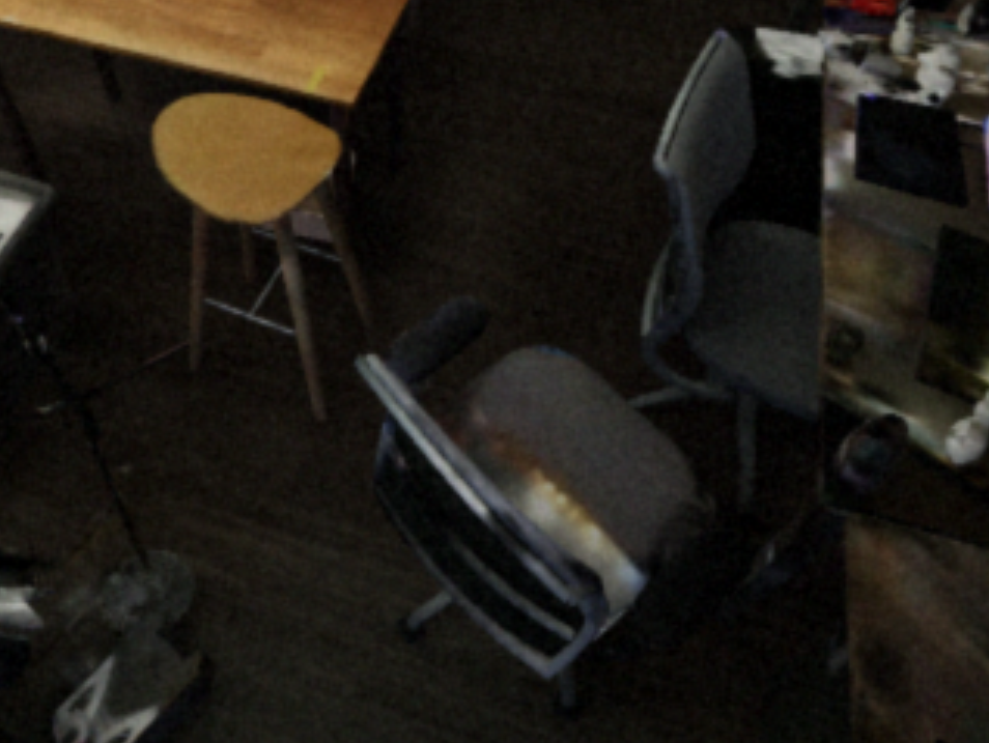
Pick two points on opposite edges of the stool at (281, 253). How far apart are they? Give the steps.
Physical span ~ 39.9 cm
Opposite edges: (193, 269), (348, 242)
Span in pixels = sqrt((348 - 193)**2 + (269 - 242)**2) = 157 px
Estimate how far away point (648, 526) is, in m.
1.613
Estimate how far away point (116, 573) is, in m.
2.120
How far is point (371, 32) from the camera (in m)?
2.196
